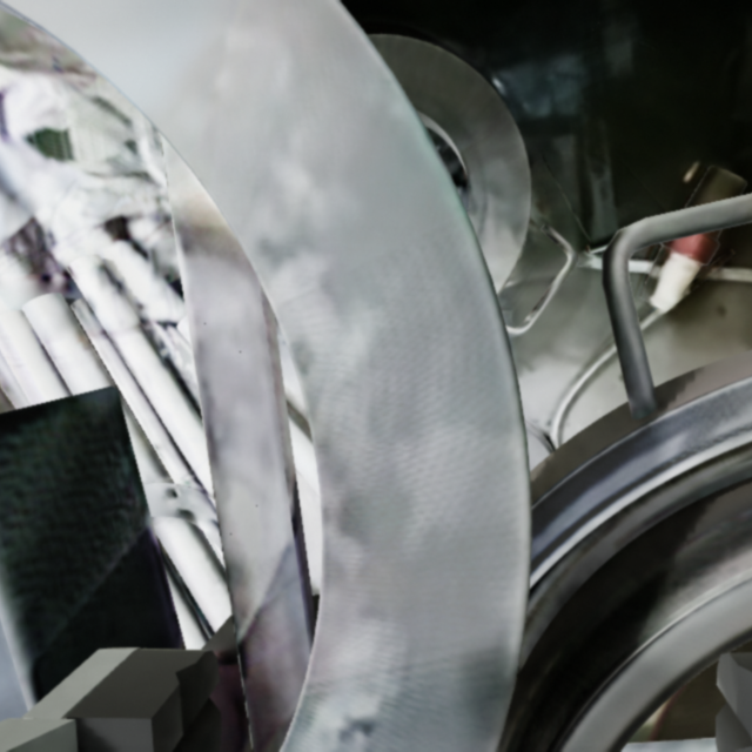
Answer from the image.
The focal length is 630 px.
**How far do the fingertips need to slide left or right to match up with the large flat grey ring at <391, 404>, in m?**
0.015 meters left

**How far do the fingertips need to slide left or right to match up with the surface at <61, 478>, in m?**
0.116 meters left

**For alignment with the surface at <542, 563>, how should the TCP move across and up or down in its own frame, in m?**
0.020 meters right, 0.016 meters down

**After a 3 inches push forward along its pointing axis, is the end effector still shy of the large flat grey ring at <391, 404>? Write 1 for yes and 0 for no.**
0

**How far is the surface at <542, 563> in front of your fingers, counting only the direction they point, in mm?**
85 millimeters

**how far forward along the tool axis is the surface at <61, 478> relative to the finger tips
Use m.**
0.090 meters

